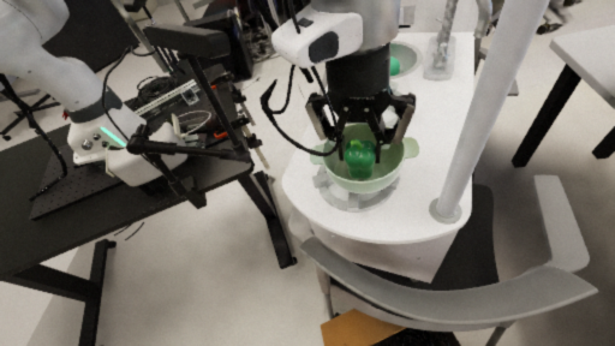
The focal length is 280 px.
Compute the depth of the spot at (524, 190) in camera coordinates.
About 1.30 m from the camera.
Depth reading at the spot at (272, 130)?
The spot at (272, 130) sits about 1.93 m away.
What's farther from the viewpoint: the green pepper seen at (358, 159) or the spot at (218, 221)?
The spot at (218, 221), by depth.
